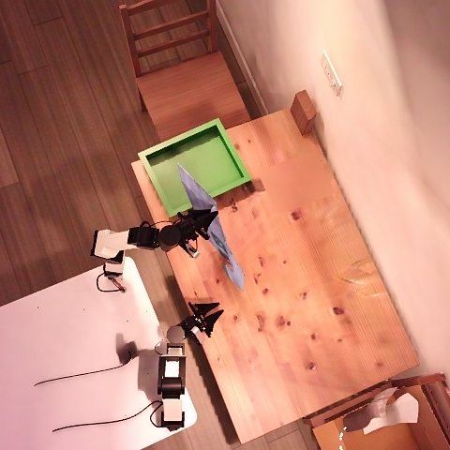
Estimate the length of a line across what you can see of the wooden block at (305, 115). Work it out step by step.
True span ≈ 15.7 cm
Endpoints: (295, 94), (311, 127)
Apparent span = √((311 - 295)² + (127 - 94)²) = 37 px
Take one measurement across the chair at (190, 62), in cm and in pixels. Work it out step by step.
True span ≈ 42.8 cm
Endpoints: (134, 75), (223, 56)
Apparent span = √((223 - 134)² + (75 - 56)²) = 91 px
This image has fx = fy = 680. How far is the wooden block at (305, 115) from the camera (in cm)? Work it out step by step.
Depth = focal length · true span / apparent span = 680 · 15.7 / 37 = 288.5 cm
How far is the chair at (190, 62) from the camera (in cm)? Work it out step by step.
Depth = focal length · true span / apparent span = 680 · 42.8 / 91 = 319.8 cm
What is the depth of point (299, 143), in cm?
283.7
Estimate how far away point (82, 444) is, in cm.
242.2
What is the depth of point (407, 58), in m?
1.850
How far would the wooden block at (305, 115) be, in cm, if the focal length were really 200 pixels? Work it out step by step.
Depth = focal length · true span / apparent span = 200 · 15.7 / 37 = 84.9 cm
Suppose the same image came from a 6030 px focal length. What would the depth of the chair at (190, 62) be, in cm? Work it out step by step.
Depth = focal length · true span / apparent span = 6030 · 42.8 / 91 = 2836.1 cm
